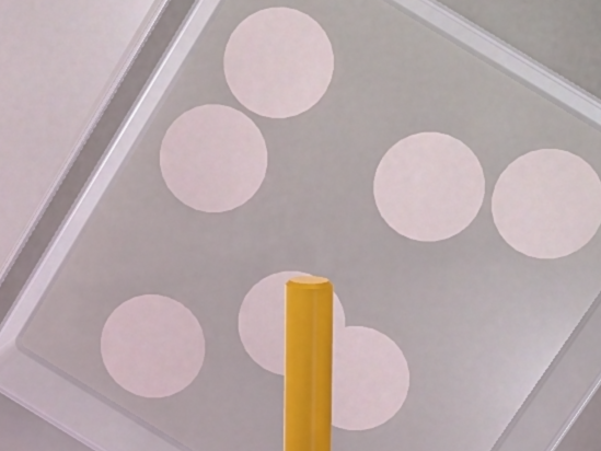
pixel (585,61) z-depth: 6.6 inches.
depth of pixel (570,13): 6.6 inches.
pixel (330,402) range from camera: 4.1 inches.
pixel (32,439) z-depth: 6.9 inches.
pixel (295,350) depth value: 4.0 inches.
